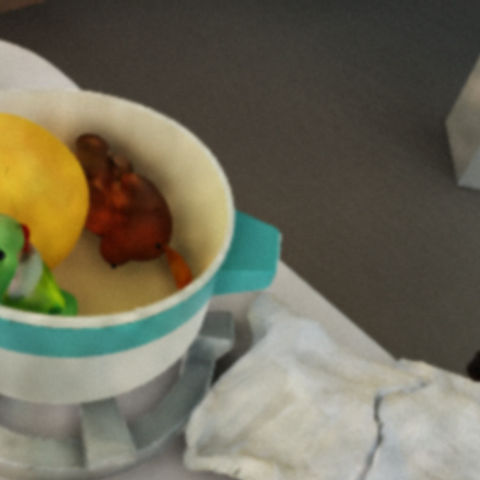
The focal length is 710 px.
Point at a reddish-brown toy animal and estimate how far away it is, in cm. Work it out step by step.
Location: (125, 225)
Opposite edges: (94, 233), (163, 195)
Size in the image = √((163 − 94)² + (233 − 195)²) = 79 px
Physical size ≈ 3.4 cm
Depth = focal length × physical size ÷ size in the image = 710 × 3.4 ÷ 79 = 30.6 cm
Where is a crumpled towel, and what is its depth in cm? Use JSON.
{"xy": [338, 436], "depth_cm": 27.6}
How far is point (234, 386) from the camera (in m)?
0.295
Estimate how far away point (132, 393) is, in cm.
30.8
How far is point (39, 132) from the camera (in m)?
0.269
